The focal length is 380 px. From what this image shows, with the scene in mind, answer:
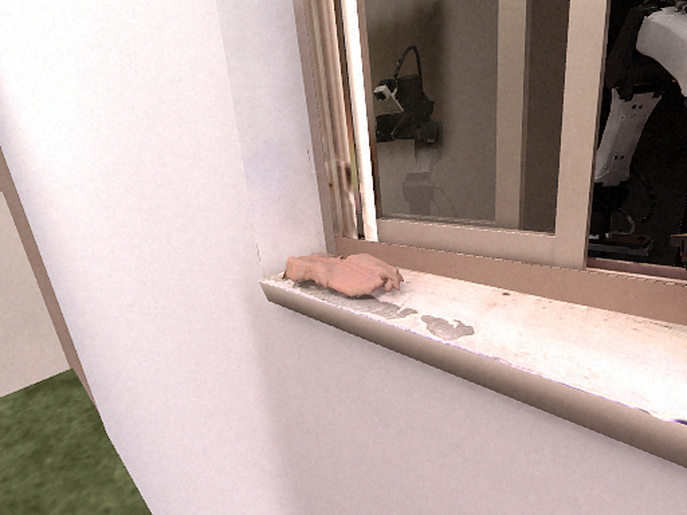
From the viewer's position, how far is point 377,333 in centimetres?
63.3

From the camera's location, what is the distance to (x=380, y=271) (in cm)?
68.9

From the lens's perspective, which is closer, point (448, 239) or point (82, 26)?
point (448, 239)

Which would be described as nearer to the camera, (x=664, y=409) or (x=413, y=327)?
(x=664, y=409)

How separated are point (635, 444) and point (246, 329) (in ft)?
2.906

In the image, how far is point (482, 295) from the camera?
2.109 feet

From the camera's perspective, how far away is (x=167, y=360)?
182.6 centimetres

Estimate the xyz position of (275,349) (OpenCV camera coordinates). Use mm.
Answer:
(-174, 237, 972)

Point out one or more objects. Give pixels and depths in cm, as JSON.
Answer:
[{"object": "window track", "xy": [646, 282], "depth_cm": 50.6}, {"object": "pinkish cloth", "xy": [360, 272], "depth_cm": 71.5}]

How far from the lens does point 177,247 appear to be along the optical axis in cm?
126.6

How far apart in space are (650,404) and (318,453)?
783mm

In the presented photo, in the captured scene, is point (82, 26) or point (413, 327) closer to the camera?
point (413, 327)

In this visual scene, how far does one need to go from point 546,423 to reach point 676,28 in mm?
533

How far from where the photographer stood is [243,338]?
1098 millimetres

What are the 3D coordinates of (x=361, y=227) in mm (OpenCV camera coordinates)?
(44, -73, 913)

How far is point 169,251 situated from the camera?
1336mm

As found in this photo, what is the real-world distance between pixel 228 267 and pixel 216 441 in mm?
996

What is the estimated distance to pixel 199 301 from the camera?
1.270 m
